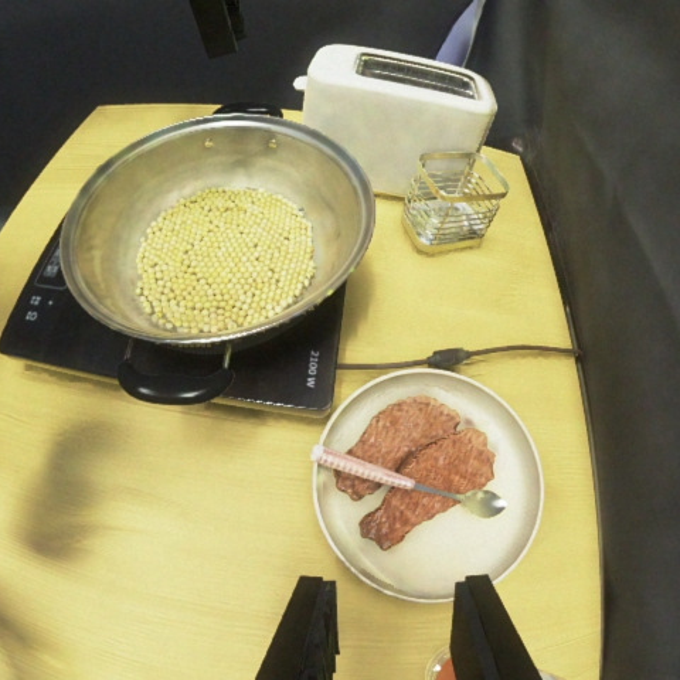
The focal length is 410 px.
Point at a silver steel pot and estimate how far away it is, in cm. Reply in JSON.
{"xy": [148, 184], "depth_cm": 36.7}
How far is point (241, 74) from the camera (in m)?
0.83
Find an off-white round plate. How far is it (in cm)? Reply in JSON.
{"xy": [444, 543], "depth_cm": 33.5}
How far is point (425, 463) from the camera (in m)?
0.35
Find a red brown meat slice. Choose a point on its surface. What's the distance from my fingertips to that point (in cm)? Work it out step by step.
Where the fingertips would meet: at (394, 619), depth ≈ 9.8 cm
Red brown meat slice: at (405, 428), depth ≈ 37.2 cm
Ahead = object depth - fingertip depth = 37.2 - 9.8 = 27.4 cm
Right of the fingertips ≈ 1.6 cm
Down from the fingertips ≈ 0.2 cm
Distance = √(ahead² + right² + down²) = √(27.4² + 1.6² + 0.2²) = 27.4 cm
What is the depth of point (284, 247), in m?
0.39
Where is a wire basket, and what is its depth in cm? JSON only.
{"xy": [454, 207], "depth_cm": 54.4}
